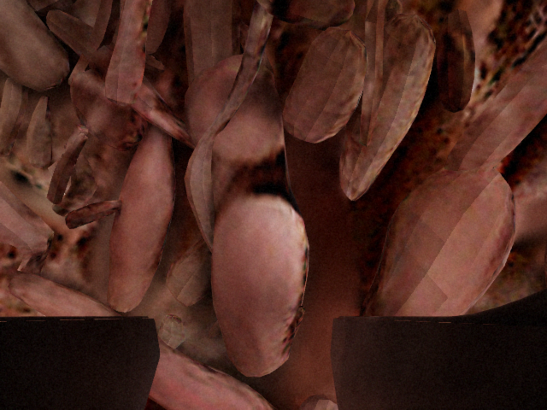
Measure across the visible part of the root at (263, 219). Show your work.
True span ≈ 2.2 cm
Edge pixels: (214, 219), (303, 219)
Span in the image = 303 - 214 = 89 px
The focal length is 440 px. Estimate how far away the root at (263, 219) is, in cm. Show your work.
Depth = focal length · true span / span in the image = 440 · 2.2 / 89 = 10.9 cm
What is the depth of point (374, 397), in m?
0.062
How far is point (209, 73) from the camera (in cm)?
9.7
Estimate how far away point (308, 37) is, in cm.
10.3
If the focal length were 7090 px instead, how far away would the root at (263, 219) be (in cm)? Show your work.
Depth = focal length · true span / span in the image = 7090 · 2.2 / 89 = 175.3 cm
